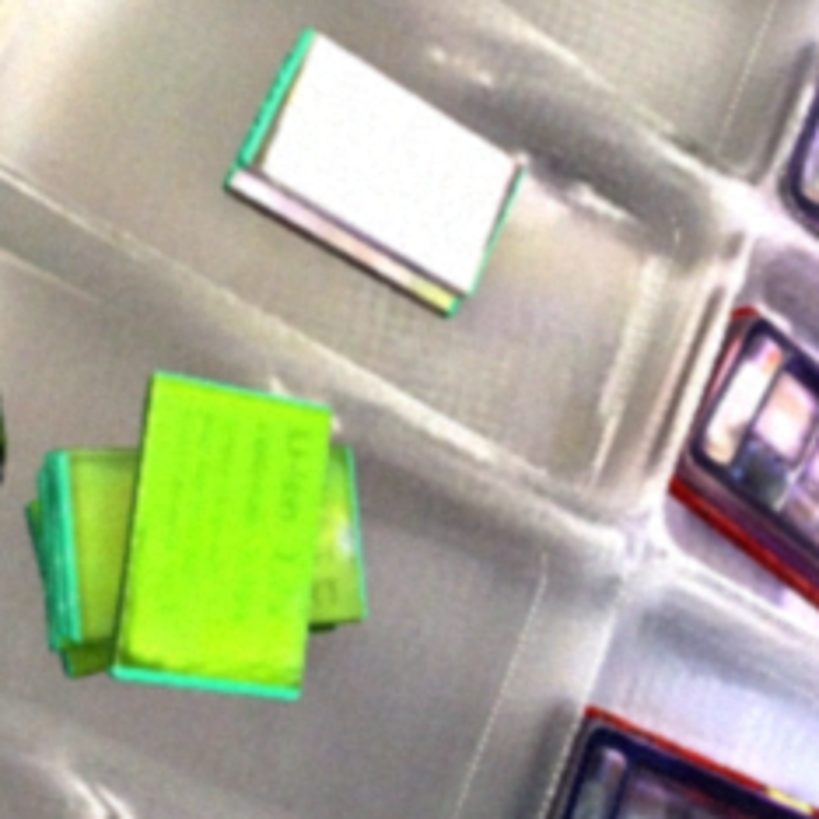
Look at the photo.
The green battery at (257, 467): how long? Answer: It's about 56 mm long.
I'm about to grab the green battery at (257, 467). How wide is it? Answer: About 34 mm across.
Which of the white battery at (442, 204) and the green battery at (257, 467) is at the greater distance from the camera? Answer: The white battery, I'd say.
